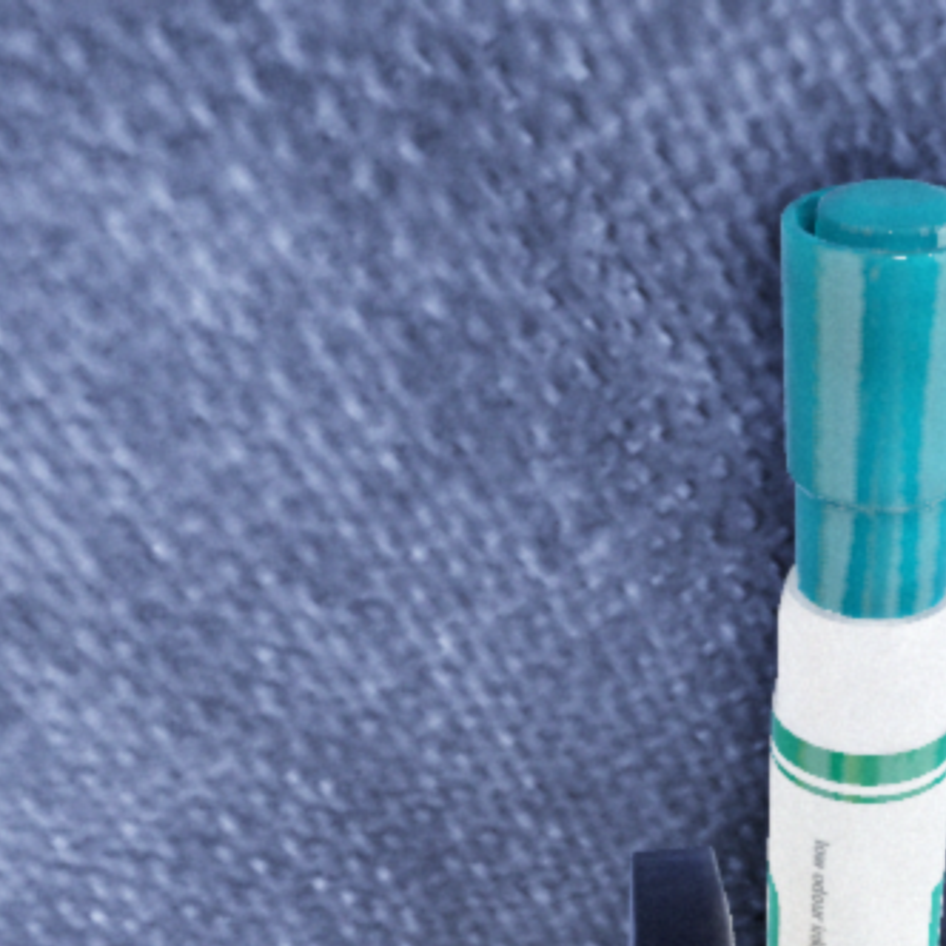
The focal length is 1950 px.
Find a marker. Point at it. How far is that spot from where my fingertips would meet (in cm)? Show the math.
Where the fingertips would meet: pixel (945, 940), depth ≈ 17.3 cm
Marker: pixel (867, 785), depth ≈ 17.8 cm
Ahead = object depth - fingertip depth = 17.8 - 17.3 = 0.5 cm
Right of the fingertips ≈ -0.6 cm
Down from the fingertips ≈ -1.4 cm
Total distance = √(ahead² + right² + down²) = √(0.5² + (-0.6)² + (-1.4)²) = 1.6 cm
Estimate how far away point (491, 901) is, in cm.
20.6
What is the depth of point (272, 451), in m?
0.18
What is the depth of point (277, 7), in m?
0.16
